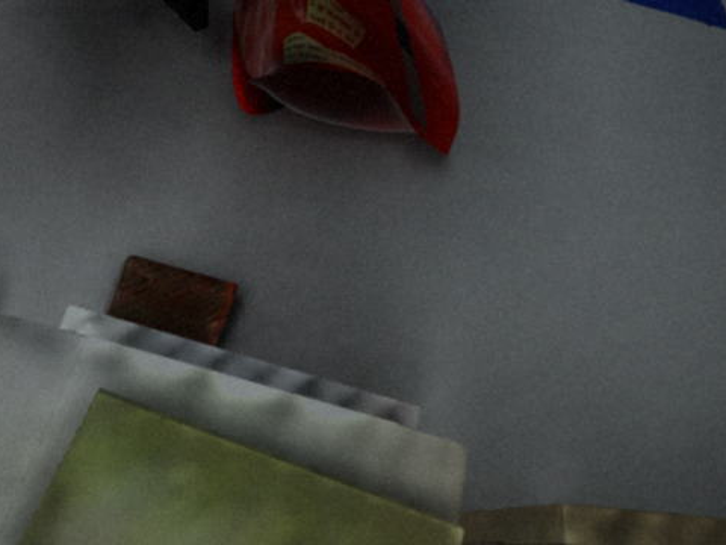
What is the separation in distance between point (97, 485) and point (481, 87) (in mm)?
330

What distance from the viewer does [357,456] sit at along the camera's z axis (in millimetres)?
142

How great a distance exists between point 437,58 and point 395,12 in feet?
0.123

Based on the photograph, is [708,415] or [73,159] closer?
[73,159]

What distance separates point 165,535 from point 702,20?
1.659 ft

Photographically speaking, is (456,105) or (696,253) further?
(696,253)

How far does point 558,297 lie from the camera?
0.344m

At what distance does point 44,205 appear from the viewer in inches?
11.31

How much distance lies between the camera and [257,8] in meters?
0.301

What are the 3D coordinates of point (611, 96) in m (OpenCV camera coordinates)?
(0.160, -0.113, 0.413)

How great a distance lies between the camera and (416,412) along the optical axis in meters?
0.152

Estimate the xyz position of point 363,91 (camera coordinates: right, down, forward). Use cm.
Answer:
(0.0, -8.1, 28.8)

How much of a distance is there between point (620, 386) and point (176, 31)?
0.301 metres

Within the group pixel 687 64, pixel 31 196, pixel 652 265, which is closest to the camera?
pixel 31 196

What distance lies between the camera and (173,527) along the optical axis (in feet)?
0.388

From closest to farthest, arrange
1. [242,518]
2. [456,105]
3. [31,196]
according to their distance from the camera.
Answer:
[242,518] < [31,196] < [456,105]

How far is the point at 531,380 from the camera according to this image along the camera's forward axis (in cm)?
32.1

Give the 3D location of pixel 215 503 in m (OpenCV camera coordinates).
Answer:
(-0.028, 0.044, 0.122)

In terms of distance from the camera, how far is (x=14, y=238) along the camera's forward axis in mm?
278

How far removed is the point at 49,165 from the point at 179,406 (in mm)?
206

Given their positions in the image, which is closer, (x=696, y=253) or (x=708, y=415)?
(x=708, y=415)

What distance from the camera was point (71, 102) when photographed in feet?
1.016

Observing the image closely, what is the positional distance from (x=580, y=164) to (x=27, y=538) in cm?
34.9
